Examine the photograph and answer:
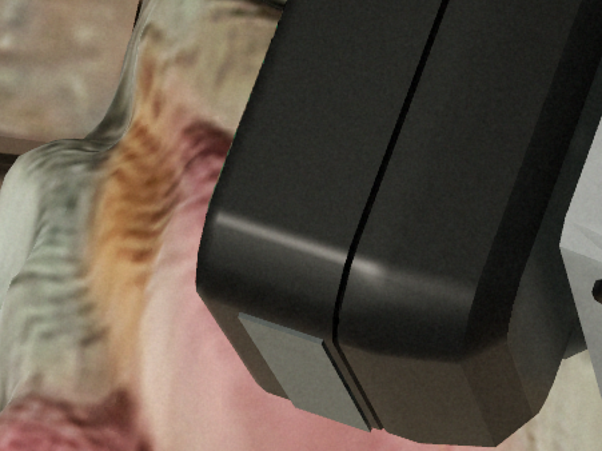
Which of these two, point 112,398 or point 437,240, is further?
point 112,398

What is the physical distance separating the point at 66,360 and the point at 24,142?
0.359 feet

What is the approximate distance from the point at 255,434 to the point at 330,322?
200mm

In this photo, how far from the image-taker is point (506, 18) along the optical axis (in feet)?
0.898

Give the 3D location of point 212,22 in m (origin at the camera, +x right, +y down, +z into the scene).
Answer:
(-0.011, -0.026, 0.490)

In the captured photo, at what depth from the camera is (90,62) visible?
0.590 metres

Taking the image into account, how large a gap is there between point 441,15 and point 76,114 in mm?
317

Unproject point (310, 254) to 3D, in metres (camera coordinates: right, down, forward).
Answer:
(0.001, 0.002, 0.271)

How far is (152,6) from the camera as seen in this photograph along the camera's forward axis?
504mm

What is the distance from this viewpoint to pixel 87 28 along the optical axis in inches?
23.29

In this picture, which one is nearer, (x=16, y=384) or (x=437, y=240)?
(x=437, y=240)

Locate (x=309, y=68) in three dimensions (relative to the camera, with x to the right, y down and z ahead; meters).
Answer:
(0.001, -0.011, 0.274)

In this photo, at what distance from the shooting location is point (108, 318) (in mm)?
485

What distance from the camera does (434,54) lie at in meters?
0.273

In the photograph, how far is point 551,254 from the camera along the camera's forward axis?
28.3cm

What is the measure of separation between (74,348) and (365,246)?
0.716ft

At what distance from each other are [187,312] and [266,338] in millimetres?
193

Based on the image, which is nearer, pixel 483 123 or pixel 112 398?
pixel 483 123

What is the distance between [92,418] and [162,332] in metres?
0.015

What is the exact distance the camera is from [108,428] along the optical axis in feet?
1.576

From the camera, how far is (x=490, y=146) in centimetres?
27.2
